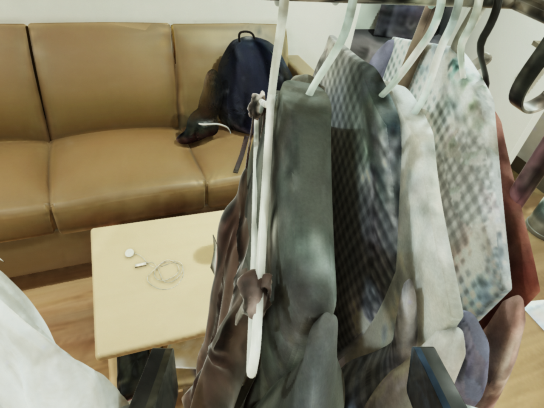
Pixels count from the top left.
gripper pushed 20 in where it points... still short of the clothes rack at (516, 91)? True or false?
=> false
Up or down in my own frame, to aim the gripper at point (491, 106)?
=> up
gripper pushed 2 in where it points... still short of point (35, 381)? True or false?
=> true
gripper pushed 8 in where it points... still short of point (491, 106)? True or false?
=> true
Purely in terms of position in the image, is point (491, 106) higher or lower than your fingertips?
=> higher
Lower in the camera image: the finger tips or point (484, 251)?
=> the finger tips
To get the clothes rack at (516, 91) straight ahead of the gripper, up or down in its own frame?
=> up
